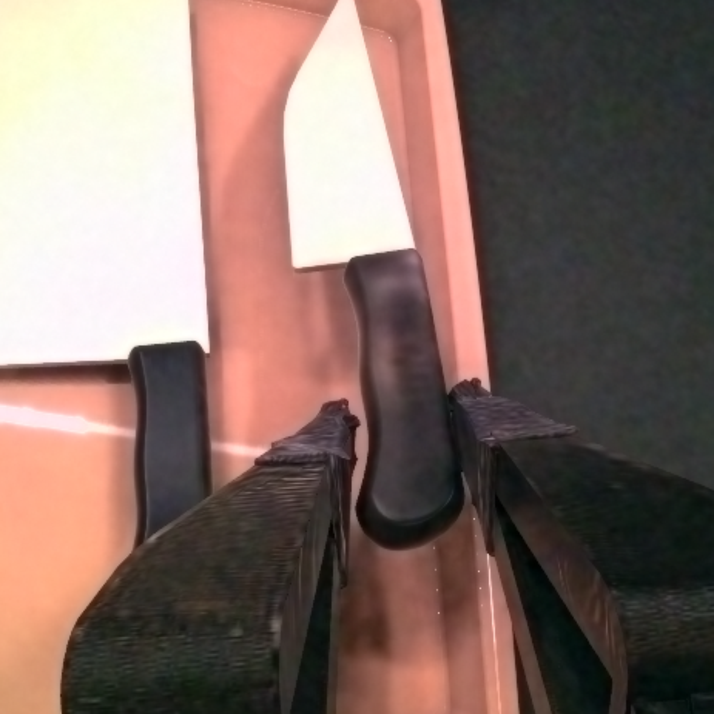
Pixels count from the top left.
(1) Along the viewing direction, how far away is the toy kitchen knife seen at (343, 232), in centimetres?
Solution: Around 16.4 cm.
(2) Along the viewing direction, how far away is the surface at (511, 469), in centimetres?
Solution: Around 11.1 cm.
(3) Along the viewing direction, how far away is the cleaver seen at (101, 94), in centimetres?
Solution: Around 19.8 cm.
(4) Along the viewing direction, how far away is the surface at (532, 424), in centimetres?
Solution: Around 12.4 cm.
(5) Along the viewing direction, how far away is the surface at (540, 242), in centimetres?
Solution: Around 21.6 cm.
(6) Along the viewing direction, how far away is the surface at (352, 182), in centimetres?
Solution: Around 17.1 cm.
